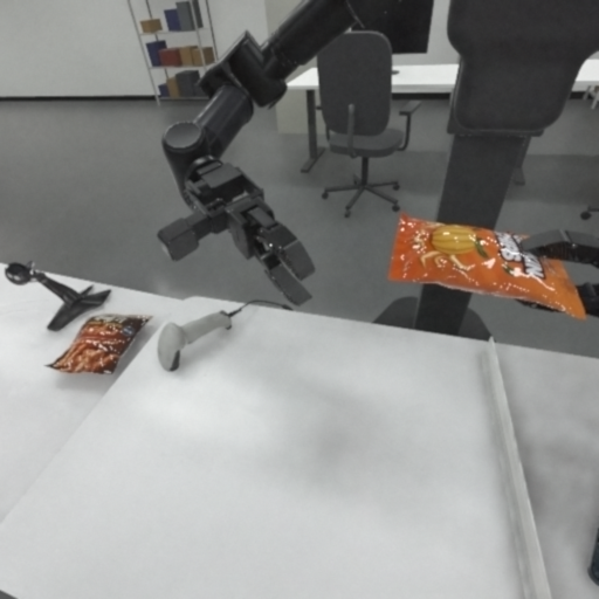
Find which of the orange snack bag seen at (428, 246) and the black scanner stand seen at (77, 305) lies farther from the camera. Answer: The black scanner stand.
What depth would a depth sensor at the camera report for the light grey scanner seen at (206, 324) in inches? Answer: 29.6 in.
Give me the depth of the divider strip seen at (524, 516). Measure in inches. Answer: 18.6 in.
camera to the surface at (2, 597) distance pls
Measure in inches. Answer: 43.0 in.
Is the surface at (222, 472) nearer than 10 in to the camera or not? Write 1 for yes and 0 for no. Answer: 0
